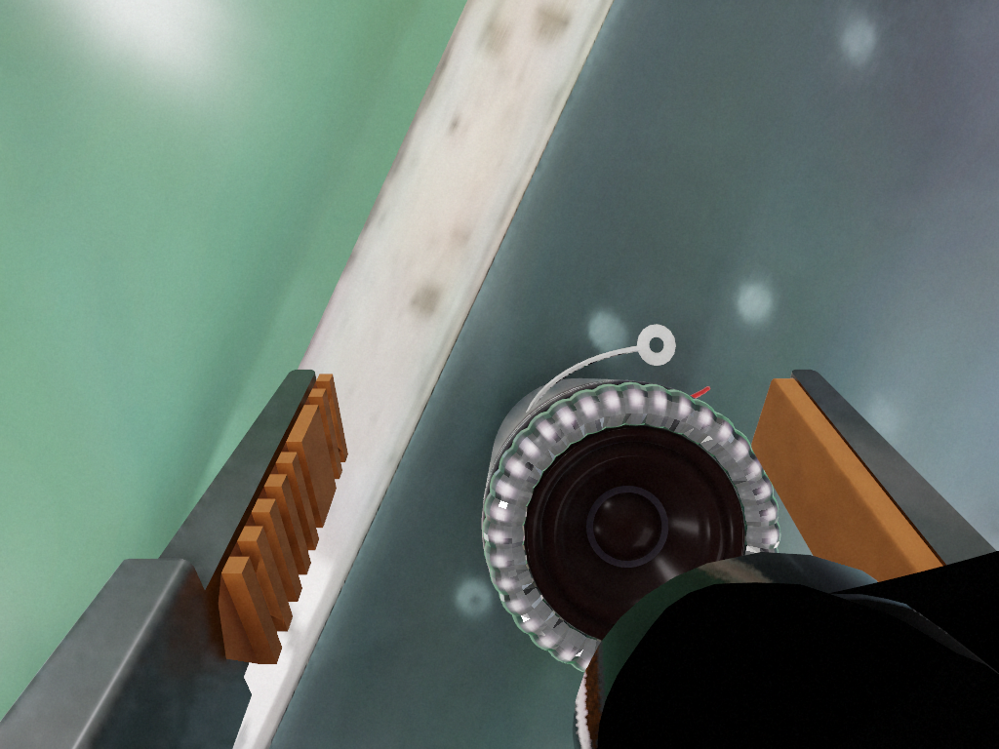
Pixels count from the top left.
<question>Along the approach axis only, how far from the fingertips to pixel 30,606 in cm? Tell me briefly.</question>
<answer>6.5 cm more.</answer>
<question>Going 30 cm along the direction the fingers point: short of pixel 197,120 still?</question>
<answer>no</answer>
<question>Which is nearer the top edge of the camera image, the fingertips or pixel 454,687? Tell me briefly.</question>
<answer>The fingertips are nearer the top of the camera image than pixel 454,687.</answer>
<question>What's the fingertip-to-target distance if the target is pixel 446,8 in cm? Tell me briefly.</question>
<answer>My estimate: 20.1 cm.</answer>
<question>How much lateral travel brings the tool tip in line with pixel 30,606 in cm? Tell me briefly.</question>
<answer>About 19.5 cm left, I think.</answer>
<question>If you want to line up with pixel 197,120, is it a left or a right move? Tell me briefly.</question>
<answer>left</answer>
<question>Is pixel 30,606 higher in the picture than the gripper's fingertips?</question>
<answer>No.</answer>
